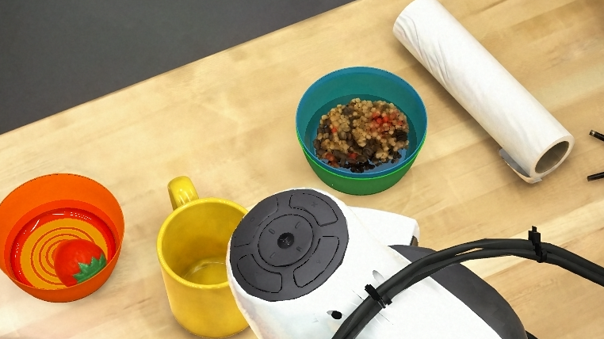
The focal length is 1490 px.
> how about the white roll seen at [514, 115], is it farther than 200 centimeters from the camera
No.
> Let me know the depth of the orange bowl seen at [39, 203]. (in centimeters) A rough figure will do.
135
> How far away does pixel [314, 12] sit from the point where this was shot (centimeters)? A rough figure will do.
275
